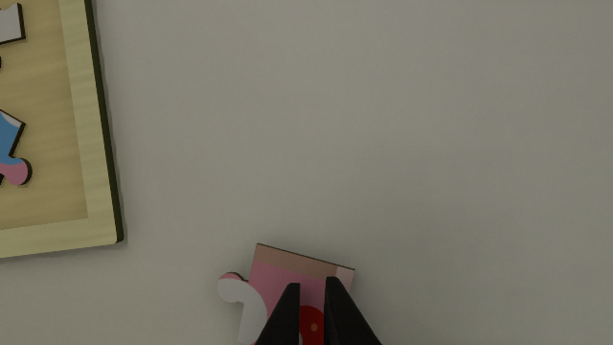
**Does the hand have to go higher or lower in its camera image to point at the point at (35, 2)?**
up

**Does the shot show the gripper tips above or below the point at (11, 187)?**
below

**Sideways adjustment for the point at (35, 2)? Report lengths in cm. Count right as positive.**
-9.0

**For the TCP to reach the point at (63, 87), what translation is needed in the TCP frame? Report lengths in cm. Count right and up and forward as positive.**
-8.0, 4.4, 4.6

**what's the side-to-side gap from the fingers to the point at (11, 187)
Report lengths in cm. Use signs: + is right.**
-9.9

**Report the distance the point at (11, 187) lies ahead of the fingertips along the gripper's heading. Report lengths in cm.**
3.4

